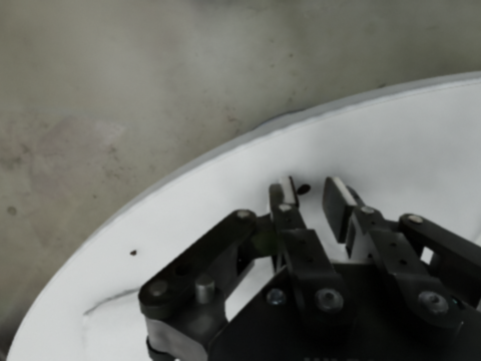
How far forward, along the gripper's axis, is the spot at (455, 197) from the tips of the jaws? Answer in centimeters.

Looks like 0.7 centimeters.

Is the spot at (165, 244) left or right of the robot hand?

Hmm, left.

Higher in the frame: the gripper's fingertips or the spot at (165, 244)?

The gripper's fingertips are higher in the frame.

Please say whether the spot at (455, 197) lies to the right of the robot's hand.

yes

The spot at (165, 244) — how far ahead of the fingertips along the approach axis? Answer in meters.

About 0.006 meters along the axis.

